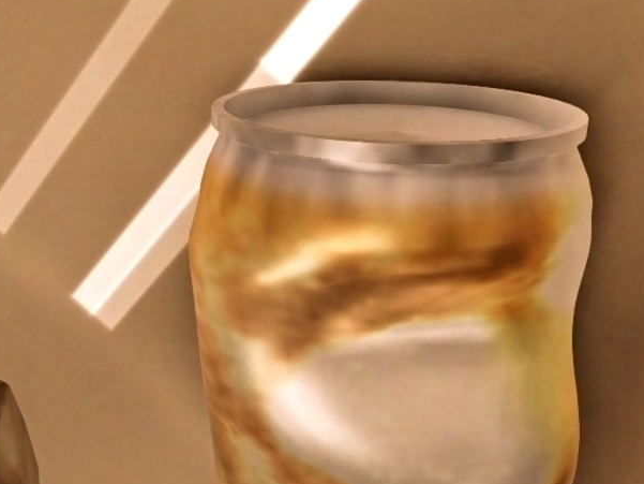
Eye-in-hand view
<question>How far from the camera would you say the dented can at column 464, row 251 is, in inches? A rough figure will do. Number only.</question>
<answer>3</answer>
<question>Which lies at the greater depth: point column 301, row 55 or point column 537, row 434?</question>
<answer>point column 301, row 55</answer>
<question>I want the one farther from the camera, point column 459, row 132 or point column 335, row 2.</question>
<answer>point column 335, row 2</answer>
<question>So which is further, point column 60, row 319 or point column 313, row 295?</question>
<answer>point column 60, row 319</answer>
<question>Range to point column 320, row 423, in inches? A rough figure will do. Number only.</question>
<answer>4</answer>
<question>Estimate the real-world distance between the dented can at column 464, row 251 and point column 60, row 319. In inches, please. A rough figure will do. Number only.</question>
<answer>5</answer>
